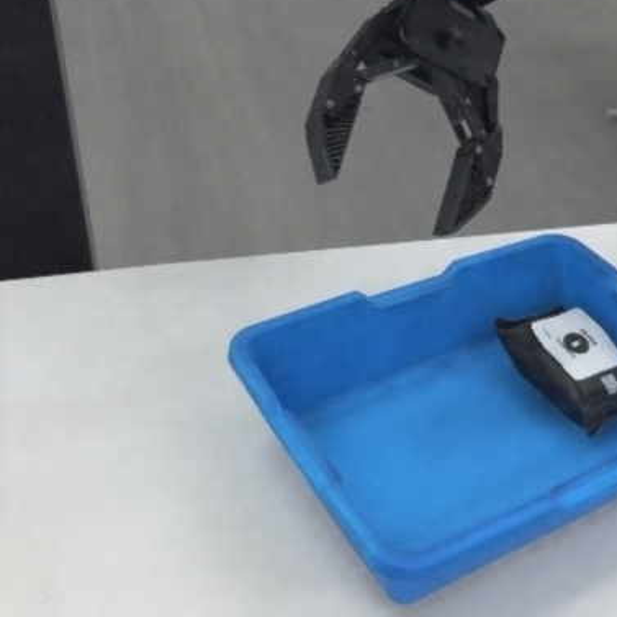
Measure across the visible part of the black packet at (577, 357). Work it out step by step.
Physical size: about 7.5 cm
Endpoints: (534, 387), (608, 336)
Size in pixels = sqrt((608 - 534)^2 + (387 - 336)^2) = 90 px
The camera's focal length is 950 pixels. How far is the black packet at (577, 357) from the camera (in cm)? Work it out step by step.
Distance from the camera = focal length * physical size / size in pixels = 950 * 7.5 / 90 = 79.2 cm
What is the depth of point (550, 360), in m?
0.741
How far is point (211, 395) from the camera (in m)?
0.734
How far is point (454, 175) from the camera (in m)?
0.685
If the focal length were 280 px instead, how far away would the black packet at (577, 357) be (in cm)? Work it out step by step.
Distance from the camera = focal length * physical size / size in pixels = 280 * 7.5 / 90 = 23.3 cm
